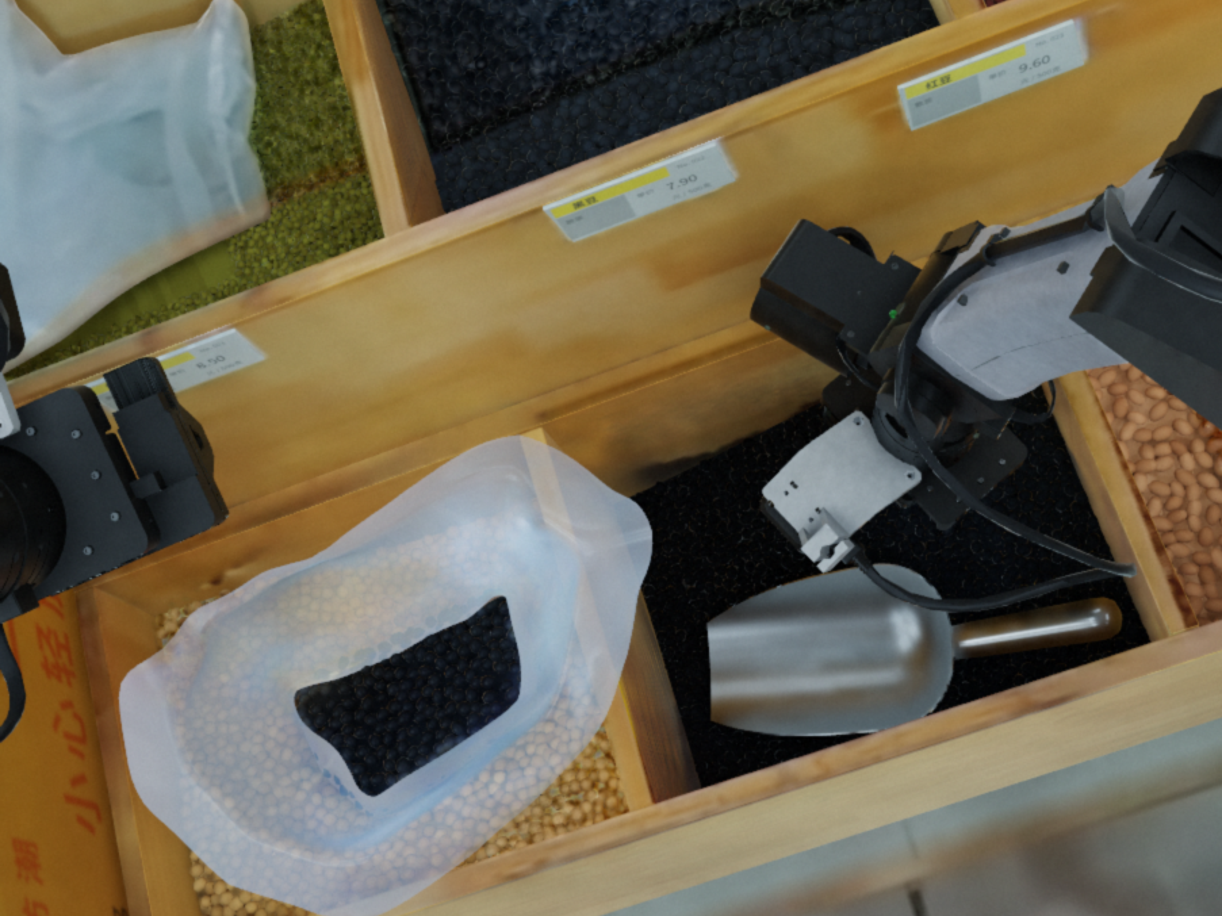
Q: How long would the translucent plastic bag at (491, 600) be if I held it up to a ruler?
A: about 0.305 m
Q: Let's figure out how wide the translucent plastic bag at (491, 600) is.
A: about 0.176 m
Q: I'm wondering how far the translucent plastic bag at (491, 600) is from the silver metal scoop at (842, 644).
A: about 0.224 m
